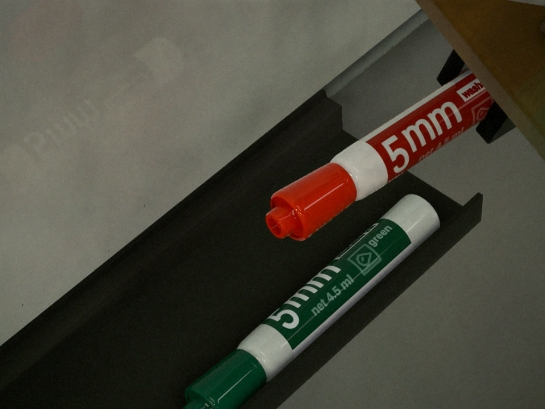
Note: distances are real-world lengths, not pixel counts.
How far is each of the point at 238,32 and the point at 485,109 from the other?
0.090 m

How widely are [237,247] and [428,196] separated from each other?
0.077m

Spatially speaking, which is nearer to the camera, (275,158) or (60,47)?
(60,47)

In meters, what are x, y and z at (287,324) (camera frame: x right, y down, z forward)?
(0.005, 0.042, 0.592)

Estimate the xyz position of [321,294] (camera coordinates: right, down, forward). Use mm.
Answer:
(17, 32, 601)

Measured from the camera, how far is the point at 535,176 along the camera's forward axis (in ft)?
2.933

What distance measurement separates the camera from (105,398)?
596 millimetres

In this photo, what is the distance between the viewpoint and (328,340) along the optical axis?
0.598 meters

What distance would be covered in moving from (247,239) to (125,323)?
5.9cm

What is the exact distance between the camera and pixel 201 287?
2.059 ft

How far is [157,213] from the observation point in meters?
0.624

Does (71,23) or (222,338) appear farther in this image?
(222,338)

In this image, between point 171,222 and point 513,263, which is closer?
point 171,222

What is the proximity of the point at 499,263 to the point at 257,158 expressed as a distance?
0.990ft

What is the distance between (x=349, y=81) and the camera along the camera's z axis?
2.238 ft

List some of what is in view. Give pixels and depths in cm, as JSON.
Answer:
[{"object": "red marker", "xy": [405, 147], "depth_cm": 57.0}]

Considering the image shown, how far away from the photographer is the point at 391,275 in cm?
61.3

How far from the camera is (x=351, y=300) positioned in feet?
1.991
